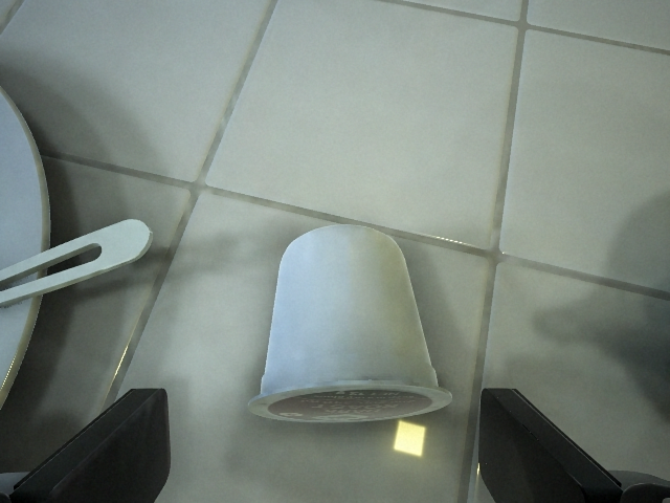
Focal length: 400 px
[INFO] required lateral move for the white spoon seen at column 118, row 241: left
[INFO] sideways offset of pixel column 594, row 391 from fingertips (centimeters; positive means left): -8.4
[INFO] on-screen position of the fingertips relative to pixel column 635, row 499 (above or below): above
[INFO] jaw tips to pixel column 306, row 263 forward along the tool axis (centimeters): 0.6
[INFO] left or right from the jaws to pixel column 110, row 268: left
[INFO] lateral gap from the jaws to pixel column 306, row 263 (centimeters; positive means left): 0.6
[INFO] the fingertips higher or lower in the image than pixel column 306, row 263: lower
